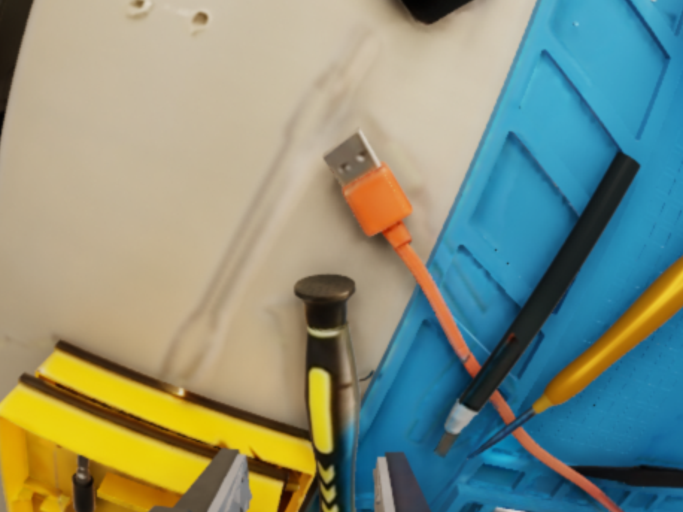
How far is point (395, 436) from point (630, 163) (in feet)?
0.394

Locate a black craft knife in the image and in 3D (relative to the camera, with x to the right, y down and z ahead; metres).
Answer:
(567,266), at (0.066, 0.003, 0.140)

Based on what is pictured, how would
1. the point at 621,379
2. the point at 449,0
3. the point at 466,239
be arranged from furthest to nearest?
the point at 621,379
the point at 466,239
the point at 449,0

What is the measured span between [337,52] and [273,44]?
18 mm

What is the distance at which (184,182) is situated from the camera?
14.9 centimetres

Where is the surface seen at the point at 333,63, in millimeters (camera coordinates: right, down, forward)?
(-2, -54, 137)

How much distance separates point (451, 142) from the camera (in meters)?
0.144

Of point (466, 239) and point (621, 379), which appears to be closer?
point (466, 239)

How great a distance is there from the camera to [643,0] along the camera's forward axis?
4.82 inches

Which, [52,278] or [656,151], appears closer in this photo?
[656,151]

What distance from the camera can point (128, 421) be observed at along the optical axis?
15.2 cm

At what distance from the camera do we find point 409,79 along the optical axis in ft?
0.454

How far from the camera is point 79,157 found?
0.481 feet

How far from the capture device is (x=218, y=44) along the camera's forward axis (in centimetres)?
13.5

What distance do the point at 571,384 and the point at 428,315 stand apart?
0.054 m

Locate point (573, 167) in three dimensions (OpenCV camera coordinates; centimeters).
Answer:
(7.0, -2.6, 14.3)

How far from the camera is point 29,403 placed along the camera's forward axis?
14.0 centimetres

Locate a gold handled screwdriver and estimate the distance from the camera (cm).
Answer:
(659, 293), 14.4 cm

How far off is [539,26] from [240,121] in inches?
3.53
